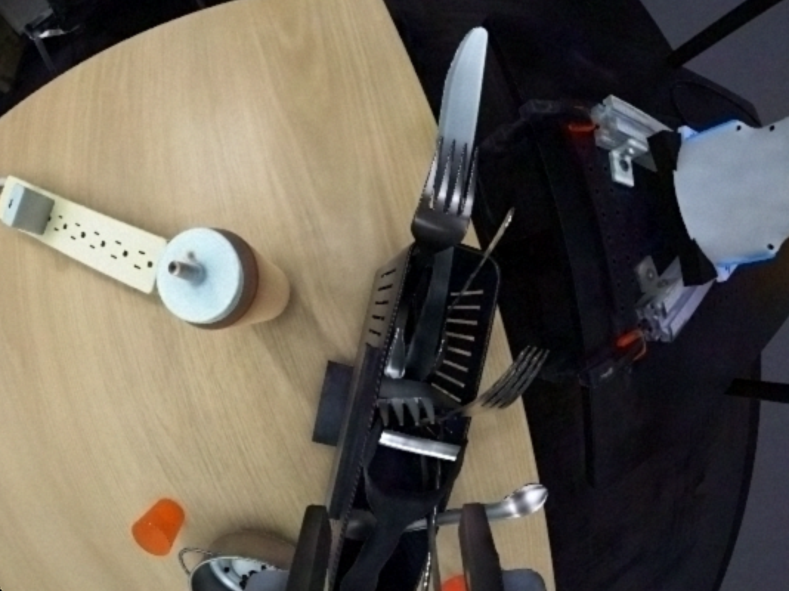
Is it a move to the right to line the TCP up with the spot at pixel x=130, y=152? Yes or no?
no

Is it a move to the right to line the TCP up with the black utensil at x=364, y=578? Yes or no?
no

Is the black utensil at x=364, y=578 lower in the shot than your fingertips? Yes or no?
yes

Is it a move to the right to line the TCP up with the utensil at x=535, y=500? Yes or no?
yes

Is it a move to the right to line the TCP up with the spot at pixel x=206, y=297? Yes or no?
no

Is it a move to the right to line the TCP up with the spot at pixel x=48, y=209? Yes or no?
no

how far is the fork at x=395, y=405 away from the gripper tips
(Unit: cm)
4.9

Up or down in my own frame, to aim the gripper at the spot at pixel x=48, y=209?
up

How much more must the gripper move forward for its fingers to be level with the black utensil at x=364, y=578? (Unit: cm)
2.6

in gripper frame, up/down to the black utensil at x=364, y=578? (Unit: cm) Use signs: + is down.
+11.0

